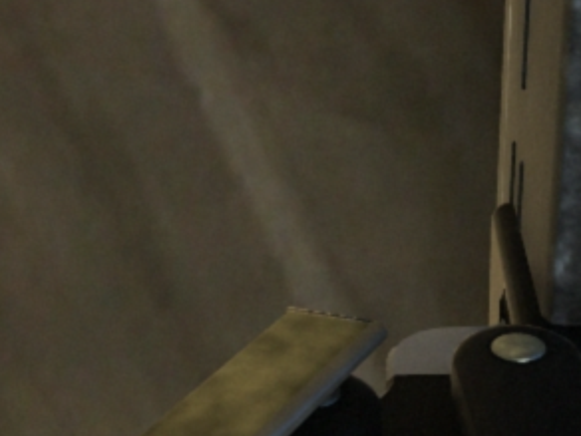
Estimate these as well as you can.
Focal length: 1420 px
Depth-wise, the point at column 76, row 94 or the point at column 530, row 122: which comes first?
point at column 530, row 122
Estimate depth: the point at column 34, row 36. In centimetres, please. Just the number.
19.6
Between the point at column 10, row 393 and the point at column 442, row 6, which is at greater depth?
point at column 10, row 393
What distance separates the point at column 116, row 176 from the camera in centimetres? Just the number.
20.7
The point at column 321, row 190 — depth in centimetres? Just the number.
20.7
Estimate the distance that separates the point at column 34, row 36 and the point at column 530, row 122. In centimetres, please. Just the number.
8.0
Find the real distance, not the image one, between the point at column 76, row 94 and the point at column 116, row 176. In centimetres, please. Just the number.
1.4
